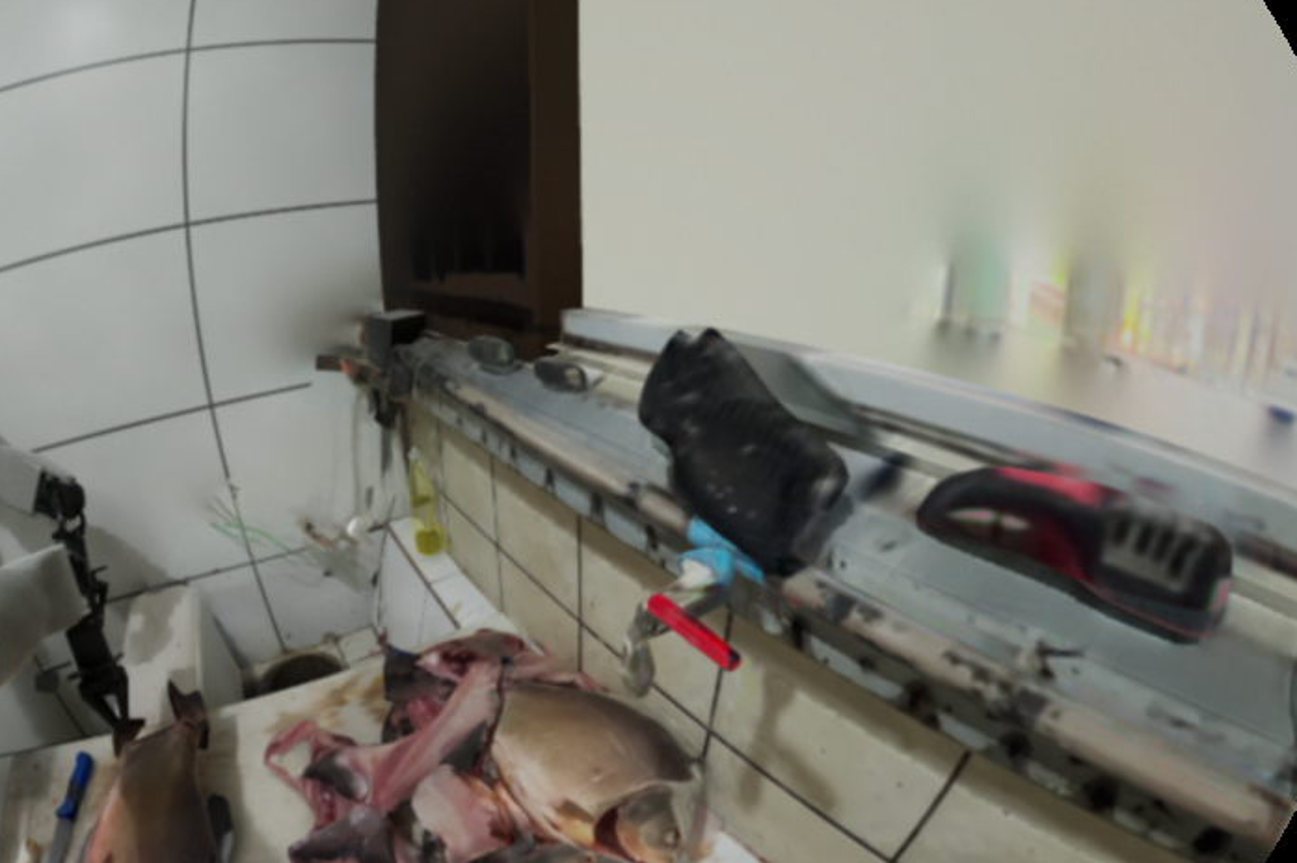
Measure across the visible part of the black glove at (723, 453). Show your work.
True size: about 9.1 cm
Opposite edges: (677, 499), (778, 401)
Apparent size = sqrt((778 - 677)^2 + (499 - 401)^2) = 141 px
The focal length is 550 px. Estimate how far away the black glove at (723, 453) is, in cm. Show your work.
Distance from the camera = focal length * true size / apparent size = 550 * 9.1 / 141 = 35.5 cm
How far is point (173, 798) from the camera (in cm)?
43.1
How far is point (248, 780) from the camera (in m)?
0.556
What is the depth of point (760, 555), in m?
0.302
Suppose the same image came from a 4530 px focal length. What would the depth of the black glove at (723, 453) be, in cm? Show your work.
Distance from the camera = focal length * true size / apparent size = 4530 * 9.1 / 141 = 292.4 cm
